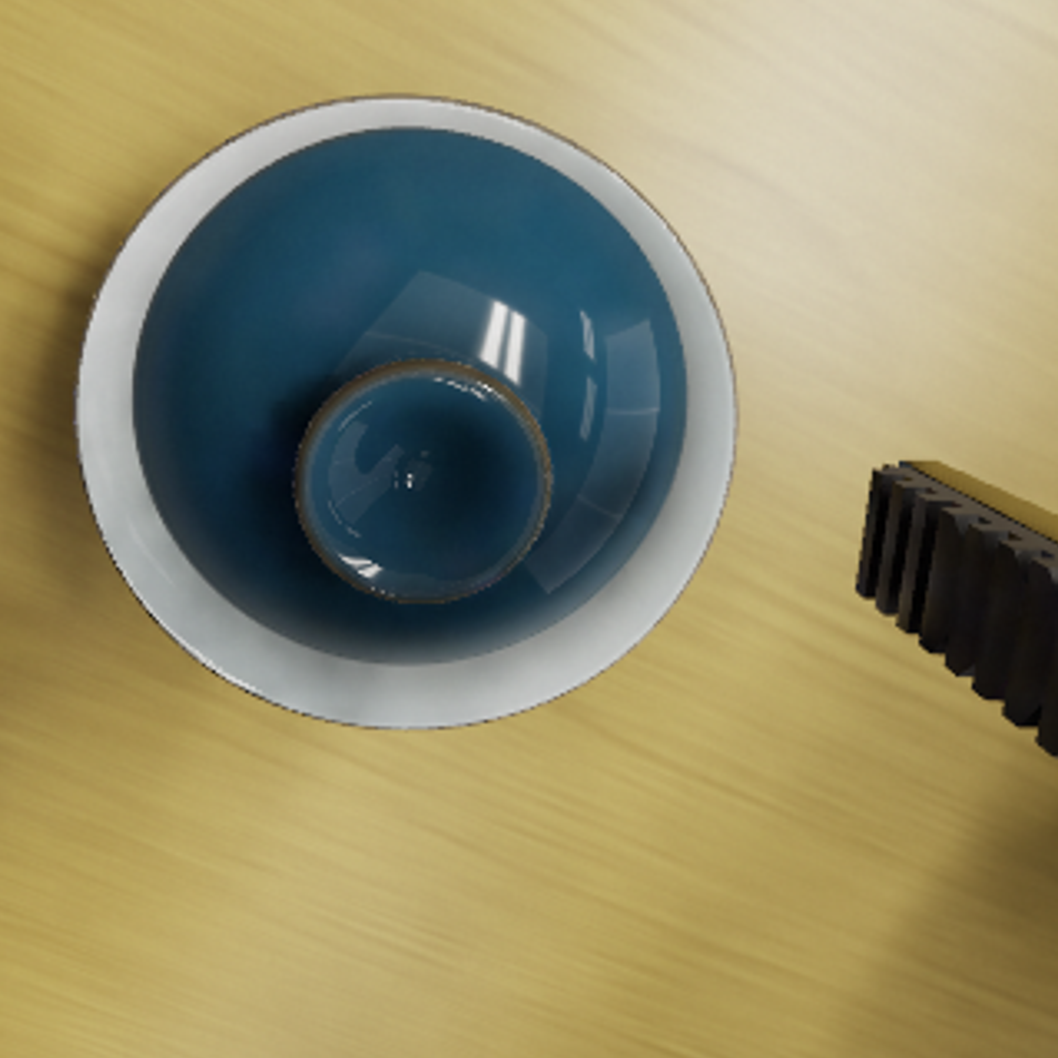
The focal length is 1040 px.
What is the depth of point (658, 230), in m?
0.12
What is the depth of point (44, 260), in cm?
17.3
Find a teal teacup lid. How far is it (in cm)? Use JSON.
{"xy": [343, 336], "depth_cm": 11.7}
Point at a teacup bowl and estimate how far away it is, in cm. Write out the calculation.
Position in the image: (601, 635)
Endpoints: (73, 411), (738, 411)
Apparent size = 738 − 73 = 665 px
Real size ≈ 8.4 cm
Distance = focal length × real size ÷ apparent size = 1040 × 8.4 ÷ 665 = 13.1 cm
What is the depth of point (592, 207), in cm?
12.4
